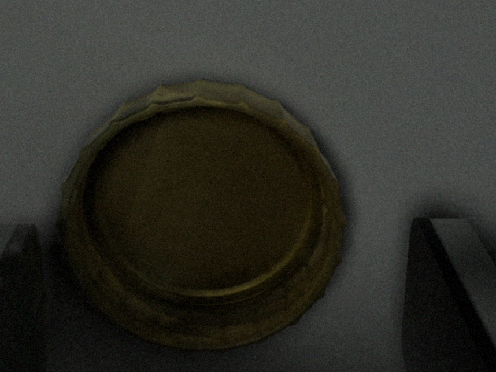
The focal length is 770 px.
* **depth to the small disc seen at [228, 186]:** 11.7 cm.
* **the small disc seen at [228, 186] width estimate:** 4.0 cm.
